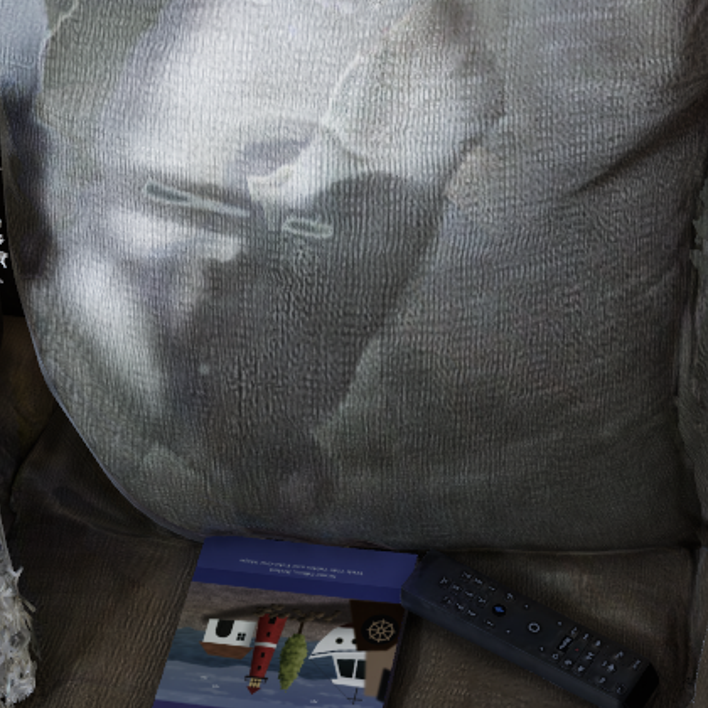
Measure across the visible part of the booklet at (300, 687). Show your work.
True span ≈ 15.8 cm
Edge pixels: (167, 657), (385, 707)
Span in the image = sqrt((385 - 167)^2 + (707 - 657)^2) = 224 px
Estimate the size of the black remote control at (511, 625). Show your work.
True span ≈ 18.1 cm
Edge pixels: (411, 574), (650, 696)
Span in the image = sqrt((650 - 411)^2 + (696 - 574)^2) = 268 px
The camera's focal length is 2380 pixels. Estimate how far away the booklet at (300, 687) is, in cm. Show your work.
Depth = focal length * true span / span in the image = 2380 * 15.8 / 224 = 167.9 cm
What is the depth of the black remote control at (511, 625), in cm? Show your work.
Depth = focal length * true span / span in the image = 2380 * 18.1 / 268 = 160.7 cm
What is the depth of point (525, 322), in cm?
158.2
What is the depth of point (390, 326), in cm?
158.1
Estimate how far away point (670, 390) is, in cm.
162.0
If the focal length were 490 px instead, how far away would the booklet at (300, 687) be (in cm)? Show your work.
Depth = focal length * true span / span in the image = 490 * 15.8 / 224 = 34.6 cm
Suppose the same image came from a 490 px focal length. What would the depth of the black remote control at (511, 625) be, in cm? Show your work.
Depth = focal length * true span / span in the image = 490 * 18.1 / 268 = 33.1 cm
